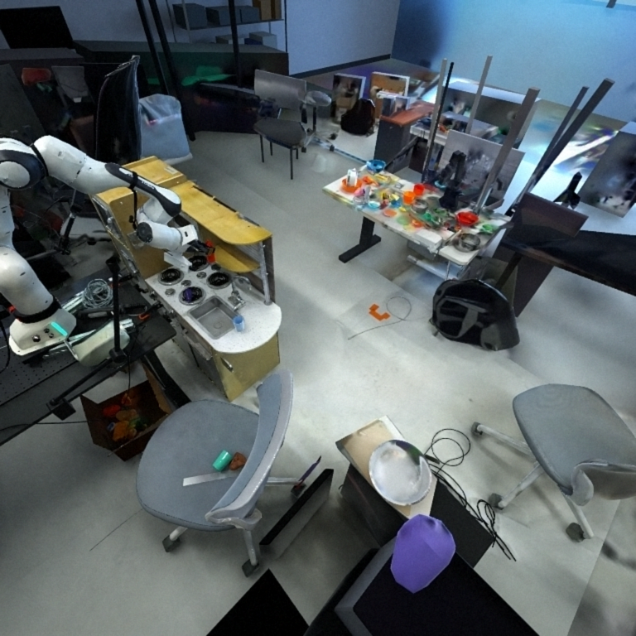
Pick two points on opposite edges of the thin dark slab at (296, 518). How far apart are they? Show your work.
Actual span: about 42.9 cm
Opposite edges: (261, 558), (331, 479)
Apparent span = sqrt((331 - 261)^2 + (558 - 479)^2) = 106 px
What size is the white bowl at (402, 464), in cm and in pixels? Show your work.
Actual span: about 20.9 cm
Opposite edges: (379, 493), (421, 452)
Apparent span = sqrt((421 - 379)^2 + (493 - 452)^2) = 59 px
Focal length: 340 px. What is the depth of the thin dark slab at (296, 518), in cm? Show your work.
Distance from the camera = focal length * actual span / apparent span = 340 * 42.9 / 106 = 137.6 cm
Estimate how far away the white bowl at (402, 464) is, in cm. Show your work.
Distance from the camera = focal length * actual span / apparent span = 340 * 20.9 / 59 = 120.4 cm
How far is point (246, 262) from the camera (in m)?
1.57
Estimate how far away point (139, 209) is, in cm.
121.9
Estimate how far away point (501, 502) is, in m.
1.59
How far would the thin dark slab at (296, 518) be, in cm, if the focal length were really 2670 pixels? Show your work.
Distance from the camera = focal length * actual span / apparent span = 2670 * 42.9 / 106 = 1080.6 cm
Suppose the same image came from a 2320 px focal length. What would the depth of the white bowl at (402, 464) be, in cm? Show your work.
Distance from the camera = focal length * actual span / apparent span = 2320 * 20.9 / 59 = 821.8 cm
